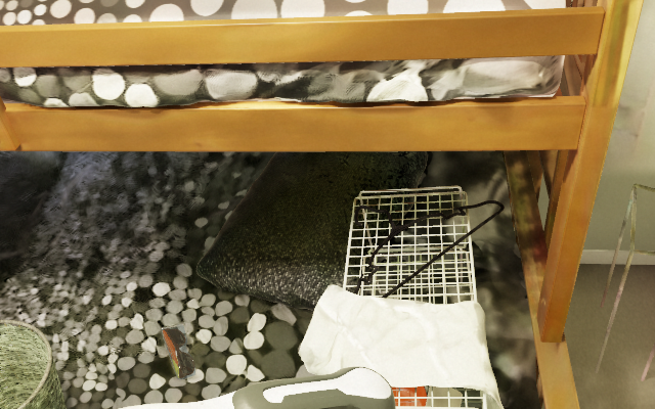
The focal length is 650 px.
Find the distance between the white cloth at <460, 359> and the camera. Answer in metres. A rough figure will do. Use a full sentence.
Seen from the camera, the white cloth at <460, 359> lies at a depth of 1.1 m.
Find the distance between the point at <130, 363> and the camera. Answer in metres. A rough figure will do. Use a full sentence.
Seen from the camera, the point at <130, 363> lies at a depth of 1.6 m.
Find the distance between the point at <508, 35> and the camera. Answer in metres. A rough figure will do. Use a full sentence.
Seen from the camera, the point at <508, 35> lies at a depth of 0.9 m.
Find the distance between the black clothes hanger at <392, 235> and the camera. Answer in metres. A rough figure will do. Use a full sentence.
Seen from the camera, the black clothes hanger at <392, 235> lies at a depth of 1.3 m.
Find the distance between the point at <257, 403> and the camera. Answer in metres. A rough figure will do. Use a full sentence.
Seen from the camera, the point at <257, 403> lies at a depth of 0.8 m.
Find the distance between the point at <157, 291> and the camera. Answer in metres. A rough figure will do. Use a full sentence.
Seen from the camera, the point at <157, 291> lies at a depth of 1.8 m.
